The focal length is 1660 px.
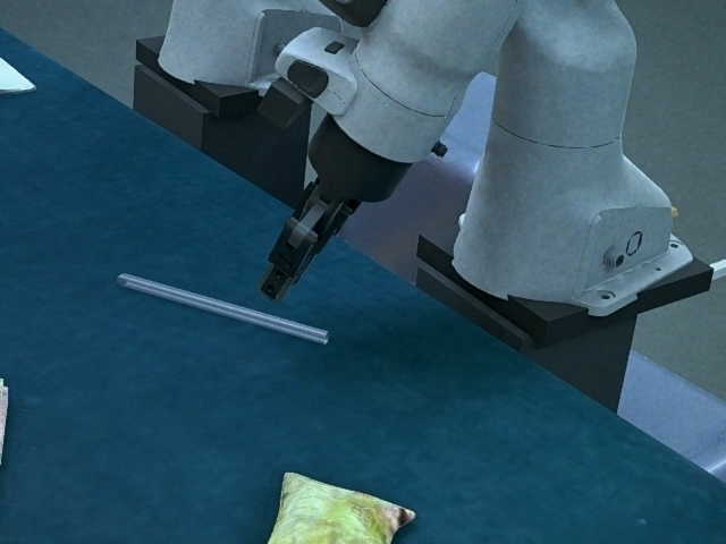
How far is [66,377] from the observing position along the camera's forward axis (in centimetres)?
125.8

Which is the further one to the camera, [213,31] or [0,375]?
[213,31]

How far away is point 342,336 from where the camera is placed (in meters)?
1.35

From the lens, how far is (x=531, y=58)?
1.32m

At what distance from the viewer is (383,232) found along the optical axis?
1.72 metres

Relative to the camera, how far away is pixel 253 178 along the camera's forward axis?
180.0cm

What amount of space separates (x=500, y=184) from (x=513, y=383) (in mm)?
175

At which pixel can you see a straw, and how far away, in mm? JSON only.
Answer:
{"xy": [161, 292], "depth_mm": 1370}

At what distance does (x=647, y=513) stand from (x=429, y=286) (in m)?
0.36

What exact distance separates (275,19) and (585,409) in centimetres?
62.7

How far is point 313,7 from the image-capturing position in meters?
1.77

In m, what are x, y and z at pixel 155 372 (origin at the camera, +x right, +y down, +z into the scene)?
(-0.159, 0.077, 1.277)

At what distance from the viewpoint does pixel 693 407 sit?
1982mm

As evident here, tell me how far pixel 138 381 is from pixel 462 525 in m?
0.28

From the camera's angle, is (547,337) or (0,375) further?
(547,337)

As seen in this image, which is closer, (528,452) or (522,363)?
(528,452)

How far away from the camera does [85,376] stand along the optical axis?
4.139 ft

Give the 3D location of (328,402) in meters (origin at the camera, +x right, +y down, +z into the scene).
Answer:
(-0.026, 0.100, 1.265)
